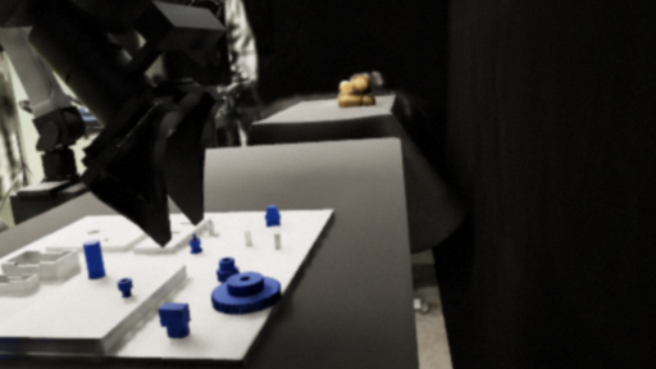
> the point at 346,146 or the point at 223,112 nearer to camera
When the point at 346,146 and the point at 223,112 are compared by distance to the camera, the closer is the point at 346,146.
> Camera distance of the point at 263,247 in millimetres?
The point at 263,247 has a depth from the camera of 637mm.
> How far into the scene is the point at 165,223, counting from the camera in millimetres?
Looking through the camera, the point at 165,223 is about 455mm away.
